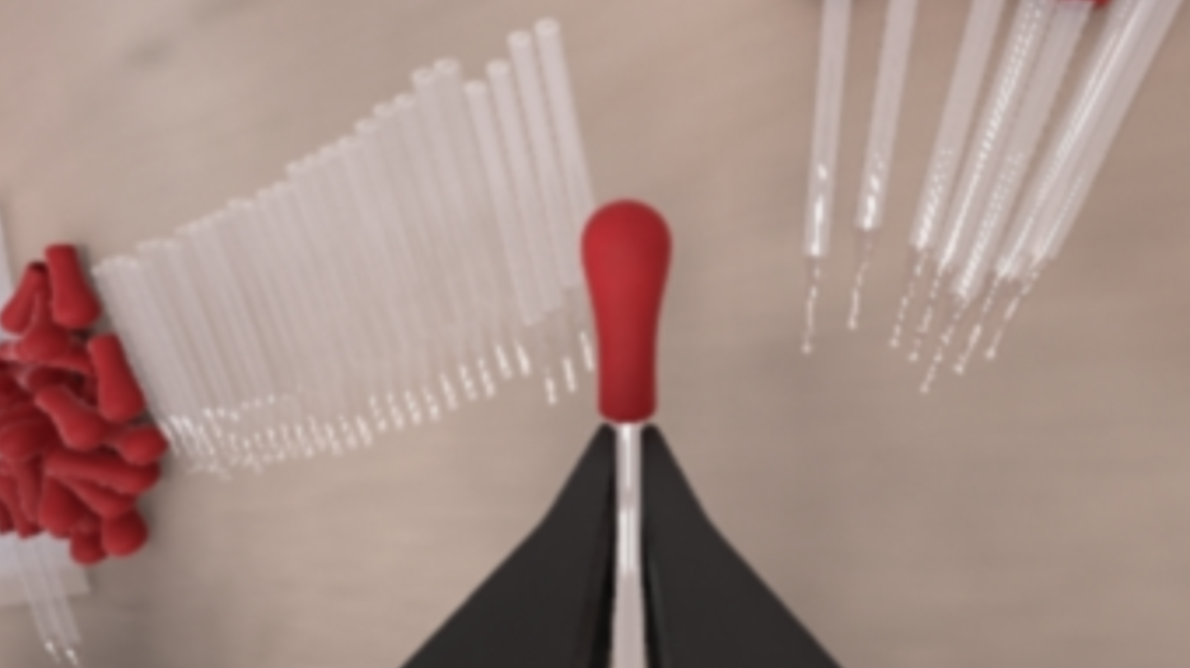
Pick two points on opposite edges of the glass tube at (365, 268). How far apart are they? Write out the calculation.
True span ≈ 9.4 cm
Edge pixels: (326, 147), (416, 422)
Span in the image = √((416 − 326)² + (422 − 147)²) = 289 px
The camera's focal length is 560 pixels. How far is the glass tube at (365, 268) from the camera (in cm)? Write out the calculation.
Distance from the camera = focal length × true span ÷ span in the image = 560 × 9.4 ÷ 289 = 18.2 cm
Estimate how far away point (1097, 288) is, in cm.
11.9
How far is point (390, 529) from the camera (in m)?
0.201
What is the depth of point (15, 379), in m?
0.261
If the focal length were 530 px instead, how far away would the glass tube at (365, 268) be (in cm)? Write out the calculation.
Distance from the camera = focal length × true span ÷ span in the image = 530 × 9.4 ÷ 289 = 17.2 cm
